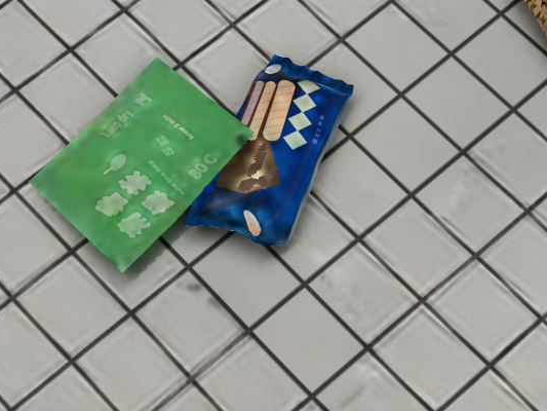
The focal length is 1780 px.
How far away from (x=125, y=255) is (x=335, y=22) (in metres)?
0.18

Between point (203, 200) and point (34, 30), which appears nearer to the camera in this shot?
point (203, 200)

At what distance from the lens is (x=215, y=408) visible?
0.86 m

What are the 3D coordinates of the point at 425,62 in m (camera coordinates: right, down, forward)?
(0.081, -0.077, 0.951)

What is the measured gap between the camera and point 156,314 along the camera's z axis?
0.89 meters

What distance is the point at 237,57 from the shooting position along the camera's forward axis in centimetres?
95.3

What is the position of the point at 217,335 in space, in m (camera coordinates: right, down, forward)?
(-0.028, 0.064, 0.881)

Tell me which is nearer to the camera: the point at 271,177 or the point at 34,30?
the point at 271,177

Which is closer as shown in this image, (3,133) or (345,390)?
(345,390)

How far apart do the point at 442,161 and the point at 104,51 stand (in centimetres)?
19.1

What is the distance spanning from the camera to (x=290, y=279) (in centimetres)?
89.4

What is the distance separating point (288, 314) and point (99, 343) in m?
0.10

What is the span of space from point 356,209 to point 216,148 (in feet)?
0.26

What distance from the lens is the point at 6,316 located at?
88.6 cm

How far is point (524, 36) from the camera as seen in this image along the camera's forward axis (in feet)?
3.14

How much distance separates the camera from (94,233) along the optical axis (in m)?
0.89

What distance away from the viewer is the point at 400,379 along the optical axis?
0.87 meters

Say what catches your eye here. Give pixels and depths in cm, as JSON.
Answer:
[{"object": "green flat packet", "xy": [151, 162], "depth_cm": 90.6}, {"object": "blue snack packet", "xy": [261, 190], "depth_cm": 89.4}]
